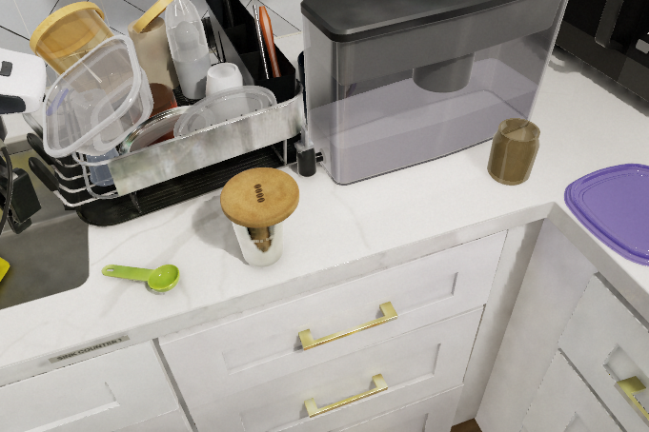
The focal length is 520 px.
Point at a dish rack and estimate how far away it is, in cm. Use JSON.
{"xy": [179, 163], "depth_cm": 72.3}
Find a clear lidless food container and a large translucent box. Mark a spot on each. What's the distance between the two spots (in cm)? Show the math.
Clear lidless food container: at (95, 89), depth ≈ 69.9 cm
Large translucent box: at (450, 75), depth ≈ 71.0 cm
Difference across the image ≈ 47.7 cm
Depth difference = 71.0 - 69.9 = 1.1 cm
Distance = √(difference across the image² + depth difference²) = √(47.7² + 1.1²) = 47.7 cm
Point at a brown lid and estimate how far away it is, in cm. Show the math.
Location: (275, 191)
Edge pixels: (220, 197), (299, 197)
Apparent size = 299 - 220 = 79 px
Physical size ≈ 9.6 cm
Distance from the camera = focal length · physical size / apparent size = 520 · 9.6 / 79 = 63.2 cm
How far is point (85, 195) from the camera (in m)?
0.811
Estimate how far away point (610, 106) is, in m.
0.886
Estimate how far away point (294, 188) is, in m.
0.639
